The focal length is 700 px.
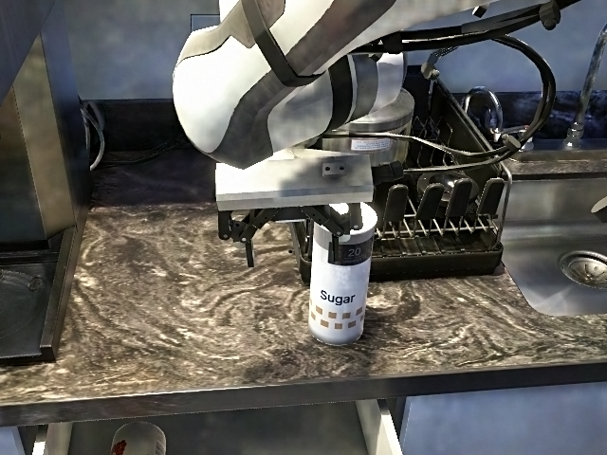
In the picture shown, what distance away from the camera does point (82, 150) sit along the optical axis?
1.121 meters

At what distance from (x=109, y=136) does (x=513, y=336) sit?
80.1 centimetres

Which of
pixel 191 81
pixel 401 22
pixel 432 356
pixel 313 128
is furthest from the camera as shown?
pixel 432 356

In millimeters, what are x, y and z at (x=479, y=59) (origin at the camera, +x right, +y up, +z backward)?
(334, 320, -1324)

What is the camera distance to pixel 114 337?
0.905m

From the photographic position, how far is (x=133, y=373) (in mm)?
857

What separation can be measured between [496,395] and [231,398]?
0.353 metres

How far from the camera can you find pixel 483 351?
0.913m

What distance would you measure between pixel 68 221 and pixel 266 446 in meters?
0.436

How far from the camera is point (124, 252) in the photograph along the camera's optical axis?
1.057 metres

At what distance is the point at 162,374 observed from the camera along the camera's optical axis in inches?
33.70

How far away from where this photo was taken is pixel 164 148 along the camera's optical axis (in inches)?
49.78

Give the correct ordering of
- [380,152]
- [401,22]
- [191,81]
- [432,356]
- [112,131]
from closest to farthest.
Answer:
[401,22] → [191,81] → [432,356] → [380,152] → [112,131]

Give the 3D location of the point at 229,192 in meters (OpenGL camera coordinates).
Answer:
(-0.062, 0.029, -0.582)

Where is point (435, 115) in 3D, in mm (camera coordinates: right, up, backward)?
(241, 205, -1271)

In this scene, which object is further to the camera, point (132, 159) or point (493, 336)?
point (132, 159)

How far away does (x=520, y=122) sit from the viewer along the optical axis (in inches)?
55.03

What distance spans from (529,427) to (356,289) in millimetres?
344

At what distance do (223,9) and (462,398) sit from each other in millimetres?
604

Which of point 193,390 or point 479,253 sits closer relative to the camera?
point 193,390

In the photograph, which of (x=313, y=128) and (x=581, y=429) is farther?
(x=581, y=429)

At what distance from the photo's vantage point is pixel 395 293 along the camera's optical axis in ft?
3.291

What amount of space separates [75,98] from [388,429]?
2.224 feet
